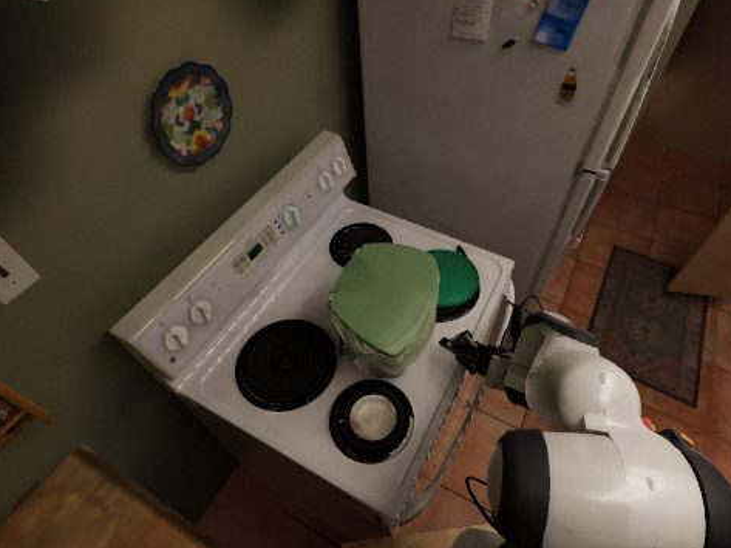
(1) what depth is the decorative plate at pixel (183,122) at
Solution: Maybe 94.0 cm.
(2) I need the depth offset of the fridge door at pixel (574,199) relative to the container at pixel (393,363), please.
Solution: by 37.1 cm
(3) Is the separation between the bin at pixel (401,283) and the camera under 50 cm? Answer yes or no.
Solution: no
